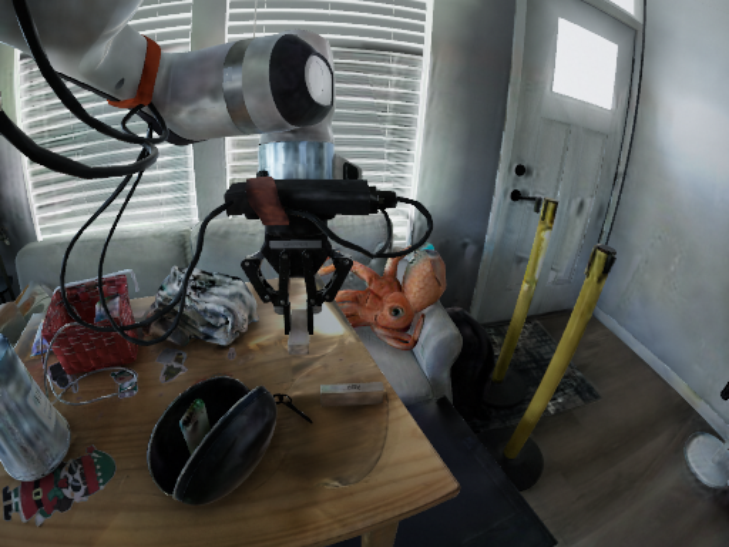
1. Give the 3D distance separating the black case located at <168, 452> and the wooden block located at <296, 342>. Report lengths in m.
0.2 metres.
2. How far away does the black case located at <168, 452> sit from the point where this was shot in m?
0.3 metres.
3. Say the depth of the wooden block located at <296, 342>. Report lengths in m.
0.4 metres.
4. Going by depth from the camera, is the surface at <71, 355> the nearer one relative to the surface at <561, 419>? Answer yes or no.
Yes.
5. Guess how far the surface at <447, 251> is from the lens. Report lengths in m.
1.9 metres.
